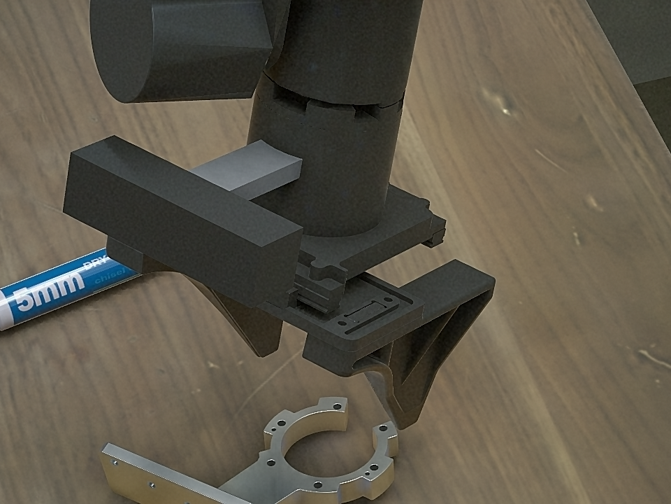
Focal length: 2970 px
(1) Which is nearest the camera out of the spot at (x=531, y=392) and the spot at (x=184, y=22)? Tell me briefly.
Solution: That would be the spot at (x=184, y=22).
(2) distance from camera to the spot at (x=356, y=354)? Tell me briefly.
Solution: I'd estimate 110.7 centimeters.
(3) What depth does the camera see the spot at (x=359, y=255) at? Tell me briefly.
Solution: The camera is 112.9 centimeters from the spot at (x=359, y=255).
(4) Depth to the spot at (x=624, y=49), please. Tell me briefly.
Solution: Depth: 269.6 centimeters.
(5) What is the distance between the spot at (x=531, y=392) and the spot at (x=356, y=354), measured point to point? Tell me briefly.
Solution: Around 20.0 centimeters, point to point.
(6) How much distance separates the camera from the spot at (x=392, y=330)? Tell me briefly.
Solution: It's roughly 112.3 centimeters from the lens.
